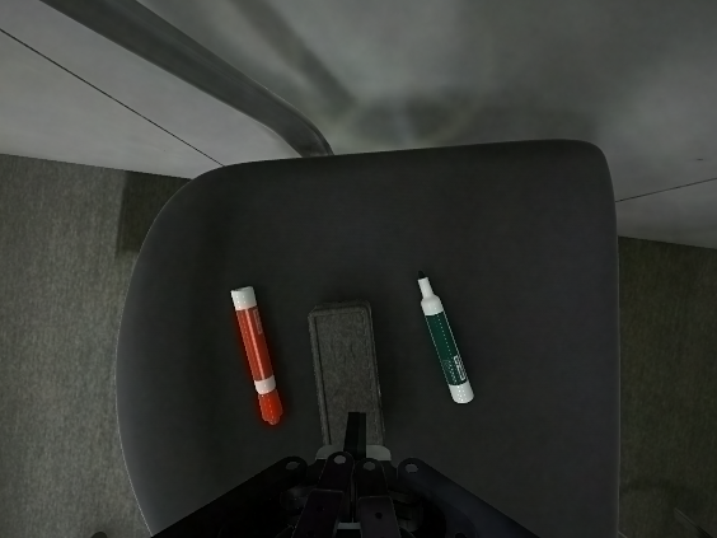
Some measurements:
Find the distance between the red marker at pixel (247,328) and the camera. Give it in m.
0.257 metres
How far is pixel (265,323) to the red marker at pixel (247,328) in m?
0.020 metres
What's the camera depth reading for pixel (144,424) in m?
0.297 metres
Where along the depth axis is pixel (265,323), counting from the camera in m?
0.274 metres
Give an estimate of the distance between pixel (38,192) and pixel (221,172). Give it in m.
1.282 metres
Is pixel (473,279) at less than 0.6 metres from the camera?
Yes
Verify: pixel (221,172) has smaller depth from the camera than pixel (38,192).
Yes
